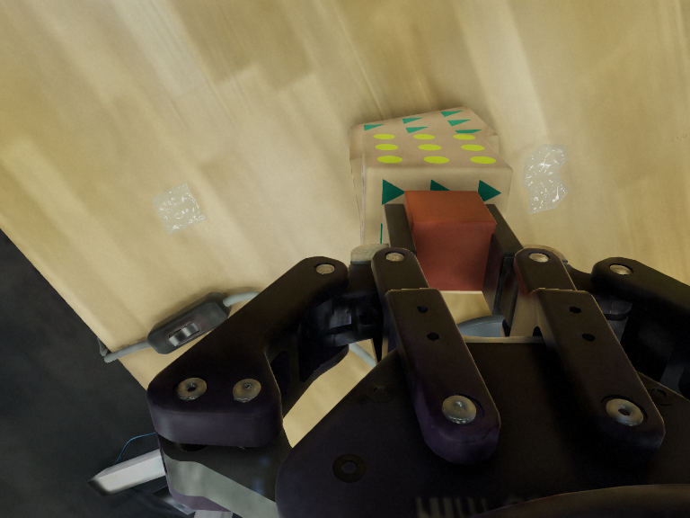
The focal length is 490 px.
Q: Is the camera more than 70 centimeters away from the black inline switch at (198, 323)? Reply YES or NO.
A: NO
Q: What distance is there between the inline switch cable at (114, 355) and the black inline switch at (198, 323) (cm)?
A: About 8.3 centimeters
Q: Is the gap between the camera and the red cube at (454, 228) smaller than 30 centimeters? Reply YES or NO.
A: YES
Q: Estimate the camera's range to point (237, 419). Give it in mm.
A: About 81 millimeters
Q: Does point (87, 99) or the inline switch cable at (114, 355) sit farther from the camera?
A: The inline switch cable at (114, 355)
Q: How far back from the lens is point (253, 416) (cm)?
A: About 8.1 centimeters
